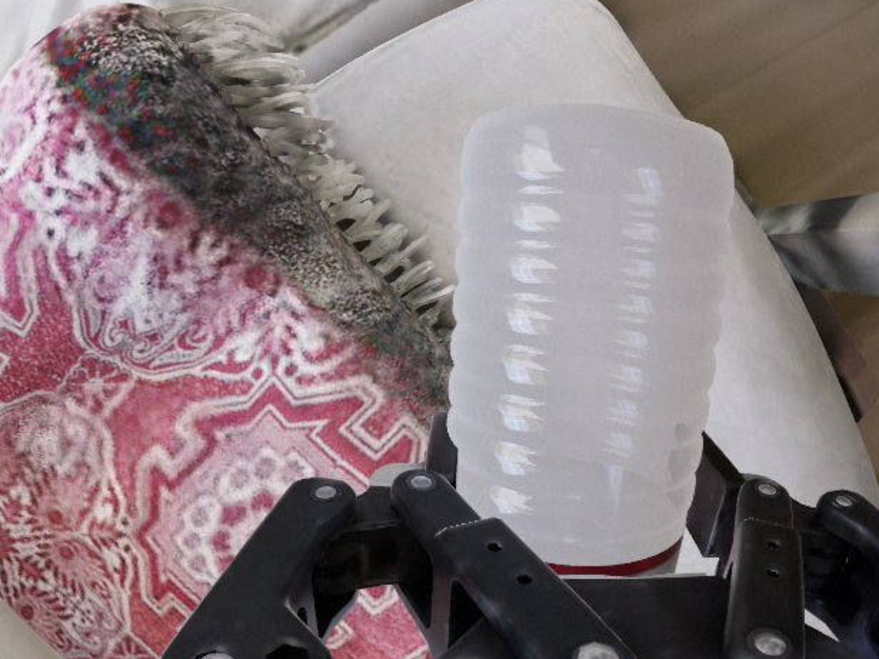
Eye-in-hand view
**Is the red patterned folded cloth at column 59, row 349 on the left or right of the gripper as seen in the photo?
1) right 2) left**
2

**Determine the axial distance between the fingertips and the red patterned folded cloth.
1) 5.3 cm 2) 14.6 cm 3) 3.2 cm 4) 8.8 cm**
4

